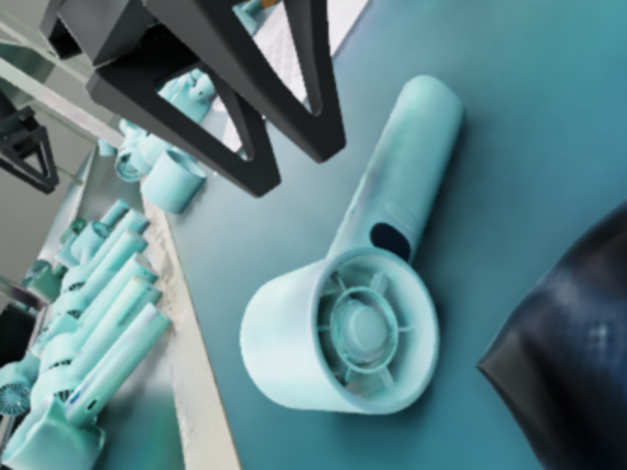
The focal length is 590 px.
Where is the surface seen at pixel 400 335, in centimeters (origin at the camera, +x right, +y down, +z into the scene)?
(3.2, 3.7, 21.7)

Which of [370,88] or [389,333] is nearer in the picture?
[389,333]

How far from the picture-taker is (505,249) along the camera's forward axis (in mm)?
207

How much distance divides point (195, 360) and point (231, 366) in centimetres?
5.3

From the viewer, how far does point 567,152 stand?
0.208 metres

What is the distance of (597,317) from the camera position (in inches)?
5.70

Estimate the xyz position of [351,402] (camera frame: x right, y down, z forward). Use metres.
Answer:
(0.012, 0.051, 0.181)

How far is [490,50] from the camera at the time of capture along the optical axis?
0.288 metres

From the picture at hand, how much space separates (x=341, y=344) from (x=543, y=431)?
0.225 feet

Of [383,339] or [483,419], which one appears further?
[383,339]

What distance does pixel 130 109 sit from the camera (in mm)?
217

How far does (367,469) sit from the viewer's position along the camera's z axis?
20.6 cm

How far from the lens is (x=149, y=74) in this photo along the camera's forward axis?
219 mm

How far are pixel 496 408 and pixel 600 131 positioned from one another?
3.90 inches

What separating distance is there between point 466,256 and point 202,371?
7.95 inches

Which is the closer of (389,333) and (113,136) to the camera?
(389,333)

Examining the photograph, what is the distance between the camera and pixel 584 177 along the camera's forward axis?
19.6 cm
